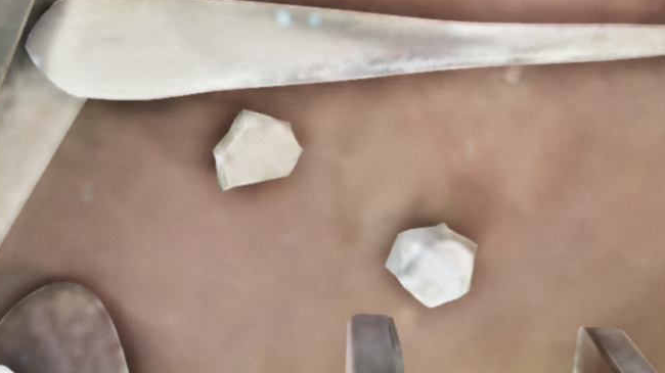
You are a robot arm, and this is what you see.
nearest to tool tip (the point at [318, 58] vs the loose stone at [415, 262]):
the loose stone at [415, 262]
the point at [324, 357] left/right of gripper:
left
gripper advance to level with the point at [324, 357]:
0.048 meters
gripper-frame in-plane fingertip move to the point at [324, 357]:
0.025 meters to the left, then 0.020 meters down
